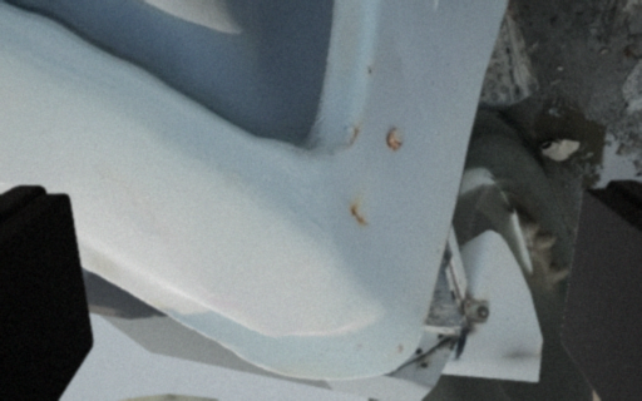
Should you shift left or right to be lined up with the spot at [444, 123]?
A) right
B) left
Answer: A
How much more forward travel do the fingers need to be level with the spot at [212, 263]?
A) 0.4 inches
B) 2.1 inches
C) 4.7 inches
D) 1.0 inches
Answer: C
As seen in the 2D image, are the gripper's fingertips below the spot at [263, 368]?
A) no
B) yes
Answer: A
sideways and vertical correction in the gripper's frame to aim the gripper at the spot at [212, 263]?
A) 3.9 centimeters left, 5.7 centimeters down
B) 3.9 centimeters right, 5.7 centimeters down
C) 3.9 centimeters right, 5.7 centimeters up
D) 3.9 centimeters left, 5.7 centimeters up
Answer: A
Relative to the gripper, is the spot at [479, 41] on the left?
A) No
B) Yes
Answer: A
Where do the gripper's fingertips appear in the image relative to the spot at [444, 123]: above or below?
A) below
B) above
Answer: A
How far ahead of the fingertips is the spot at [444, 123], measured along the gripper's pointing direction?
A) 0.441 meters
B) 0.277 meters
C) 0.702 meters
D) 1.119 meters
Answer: B
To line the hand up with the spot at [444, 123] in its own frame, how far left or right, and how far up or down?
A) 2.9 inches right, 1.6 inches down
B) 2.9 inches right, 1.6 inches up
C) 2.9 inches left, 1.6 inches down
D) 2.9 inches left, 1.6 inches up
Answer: A
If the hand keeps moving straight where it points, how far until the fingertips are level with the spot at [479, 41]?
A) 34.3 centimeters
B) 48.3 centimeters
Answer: A
